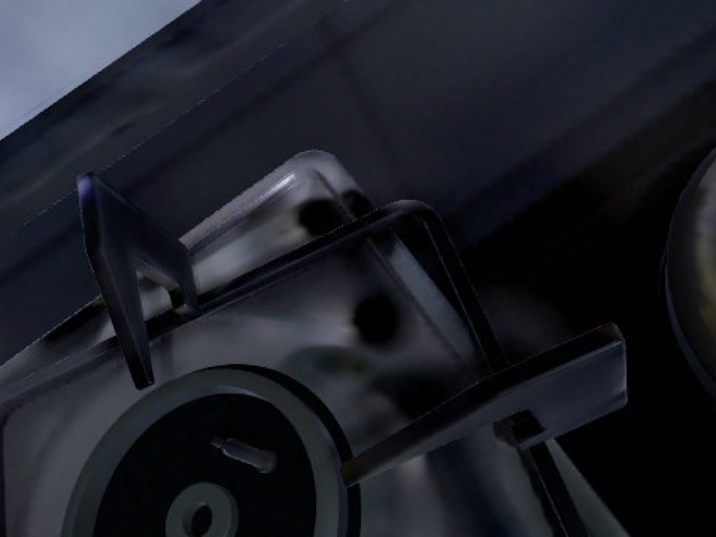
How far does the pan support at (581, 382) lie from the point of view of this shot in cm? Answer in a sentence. That's 14.8 cm.
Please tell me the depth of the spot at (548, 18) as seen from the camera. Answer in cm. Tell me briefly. Close to 26.1 cm.
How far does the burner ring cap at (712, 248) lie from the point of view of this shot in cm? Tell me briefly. Estimated at 16.7 cm.
